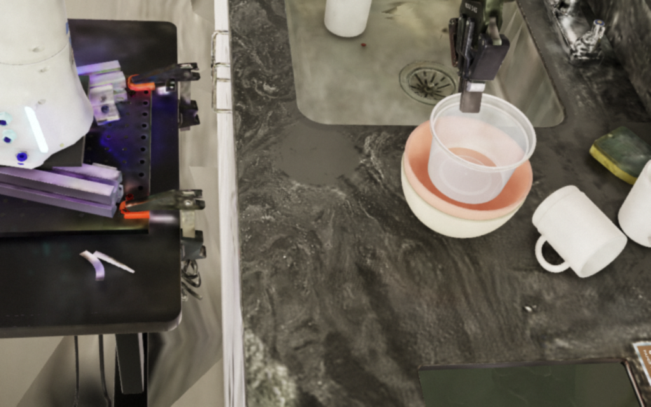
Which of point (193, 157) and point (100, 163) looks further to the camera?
point (193, 157)

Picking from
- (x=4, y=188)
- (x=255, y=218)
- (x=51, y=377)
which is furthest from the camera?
(x=51, y=377)

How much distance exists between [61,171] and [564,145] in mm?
673

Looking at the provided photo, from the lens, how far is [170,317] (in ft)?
3.153

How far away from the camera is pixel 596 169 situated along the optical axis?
105.0 cm

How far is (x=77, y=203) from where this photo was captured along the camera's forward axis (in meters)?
1.021

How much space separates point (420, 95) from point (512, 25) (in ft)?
0.621

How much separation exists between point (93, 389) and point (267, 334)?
3.241 feet

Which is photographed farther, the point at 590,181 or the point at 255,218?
the point at 590,181

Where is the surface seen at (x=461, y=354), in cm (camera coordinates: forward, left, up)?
(83.7, -14.5, -16.1)

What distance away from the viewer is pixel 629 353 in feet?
2.837

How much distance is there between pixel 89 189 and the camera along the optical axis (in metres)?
1.001

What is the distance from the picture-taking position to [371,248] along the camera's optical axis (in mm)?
915

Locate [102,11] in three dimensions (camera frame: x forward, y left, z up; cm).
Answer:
(250.5, 71.3, 61.3)

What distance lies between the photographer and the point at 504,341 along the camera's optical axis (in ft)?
2.802

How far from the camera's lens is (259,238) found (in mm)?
904

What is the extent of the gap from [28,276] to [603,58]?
2.921ft

